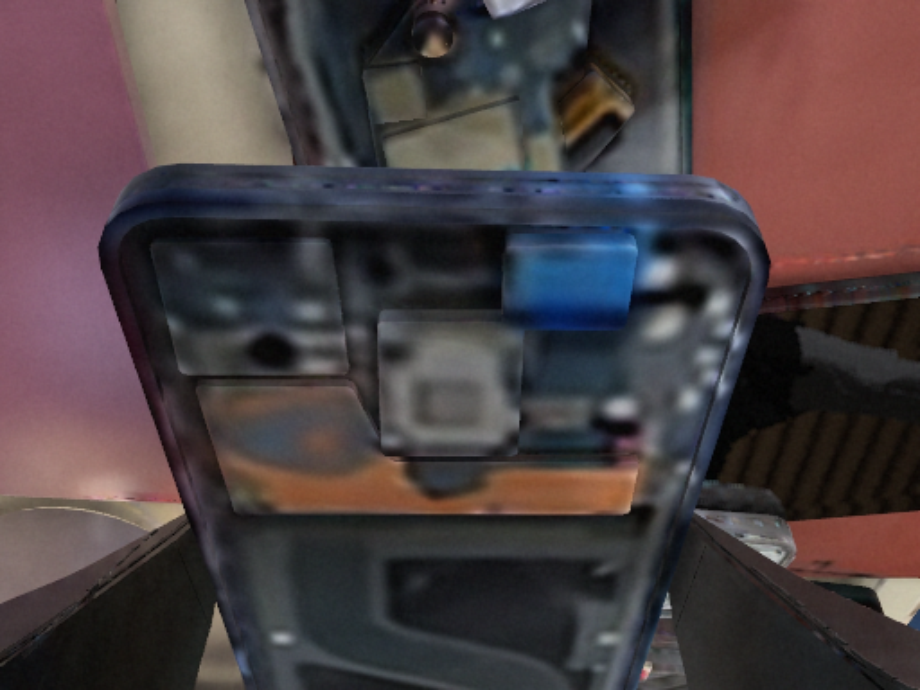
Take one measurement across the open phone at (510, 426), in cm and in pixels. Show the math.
Actual span: about 7.4 cm
Endpoints: (156, 426), (720, 426)
Span in the image = 720 - 156 = 564 px
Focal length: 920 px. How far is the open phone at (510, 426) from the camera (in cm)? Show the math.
Depth = focal length * actual span / span in the image = 920 * 7.4 / 564 = 12.1 cm
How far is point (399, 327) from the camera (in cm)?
10.5
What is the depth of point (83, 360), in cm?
22.3
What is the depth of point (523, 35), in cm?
16.2
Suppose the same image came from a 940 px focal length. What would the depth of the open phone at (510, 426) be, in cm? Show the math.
Depth = focal length * actual span / span in the image = 940 * 7.4 / 564 = 12.3 cm
